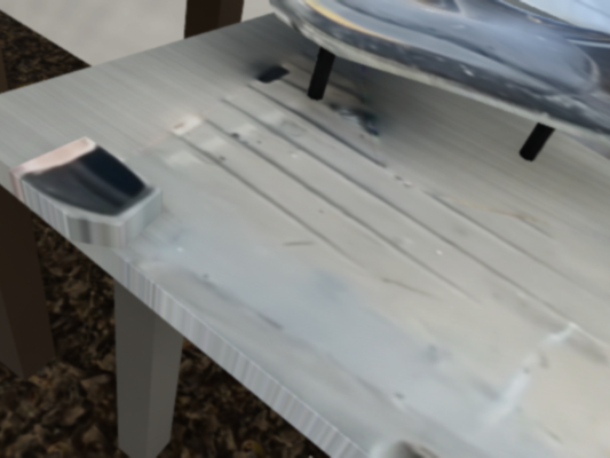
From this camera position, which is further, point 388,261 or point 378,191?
point 378,191

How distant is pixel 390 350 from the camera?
31.1cm

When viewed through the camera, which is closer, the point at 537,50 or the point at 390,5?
the point at 390,5

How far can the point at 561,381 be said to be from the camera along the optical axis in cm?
32.1

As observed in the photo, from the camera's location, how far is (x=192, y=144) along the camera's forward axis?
0.388 metres

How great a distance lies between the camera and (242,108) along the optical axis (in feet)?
1.400

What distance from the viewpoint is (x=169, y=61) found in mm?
448

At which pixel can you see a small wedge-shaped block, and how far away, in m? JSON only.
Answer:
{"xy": [92, 175], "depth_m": 0.322}

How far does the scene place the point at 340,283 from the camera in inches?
13.16

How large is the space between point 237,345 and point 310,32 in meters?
0.193

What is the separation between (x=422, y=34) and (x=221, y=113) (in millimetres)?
152

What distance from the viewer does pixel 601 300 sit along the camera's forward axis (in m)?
0.370

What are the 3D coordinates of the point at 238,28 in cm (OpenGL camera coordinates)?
(-6.0, 18.0, -50.4)

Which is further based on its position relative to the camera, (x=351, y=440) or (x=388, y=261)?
(x=388, y=261)

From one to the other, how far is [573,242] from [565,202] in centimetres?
4.2

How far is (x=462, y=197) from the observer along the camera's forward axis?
41.0cm

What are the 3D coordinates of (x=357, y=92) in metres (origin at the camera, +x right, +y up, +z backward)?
(0.044, 0.115, -0.474)

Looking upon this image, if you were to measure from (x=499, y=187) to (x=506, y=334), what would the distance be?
134 millimetres
